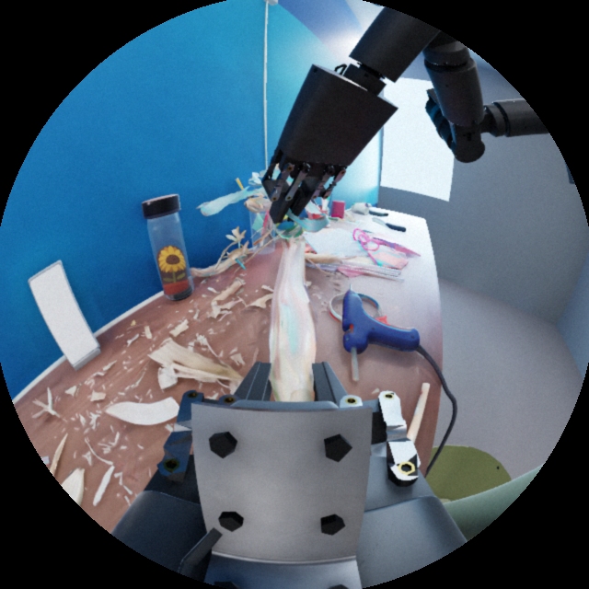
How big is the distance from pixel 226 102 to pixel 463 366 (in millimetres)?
1748

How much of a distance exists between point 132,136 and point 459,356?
1.838 m

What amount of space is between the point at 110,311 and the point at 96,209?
18.7 cm

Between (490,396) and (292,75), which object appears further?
(490,396)

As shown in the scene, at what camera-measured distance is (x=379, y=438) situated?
0.084m

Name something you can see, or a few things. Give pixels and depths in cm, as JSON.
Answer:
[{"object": "curved whitish slab", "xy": [60, 305], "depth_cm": 16.3}, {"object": "blue glue gun", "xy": [353, 340], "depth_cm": 24.8}, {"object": "clear bottle", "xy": [170, 225], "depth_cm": 28.5}, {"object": "cream brown husk", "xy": [174, 357], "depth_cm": 23.1}]

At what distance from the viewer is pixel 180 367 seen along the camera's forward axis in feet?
0.698

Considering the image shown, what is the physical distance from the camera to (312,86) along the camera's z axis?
0.103 metres

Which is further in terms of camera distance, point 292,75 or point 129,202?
point 292,75

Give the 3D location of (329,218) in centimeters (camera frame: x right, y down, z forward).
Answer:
(16.8, -36.0, 93.3)

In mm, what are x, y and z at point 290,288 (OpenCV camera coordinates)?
(-5, -7, 259)

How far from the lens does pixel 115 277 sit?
0.279 metres

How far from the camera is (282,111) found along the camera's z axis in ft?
1.627

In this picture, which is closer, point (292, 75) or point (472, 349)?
point (292, 75)

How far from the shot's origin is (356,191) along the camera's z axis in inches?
52.64

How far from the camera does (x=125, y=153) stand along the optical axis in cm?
21.5

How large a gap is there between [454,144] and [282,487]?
1.373 feet

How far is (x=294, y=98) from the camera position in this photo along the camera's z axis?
1.667 feet
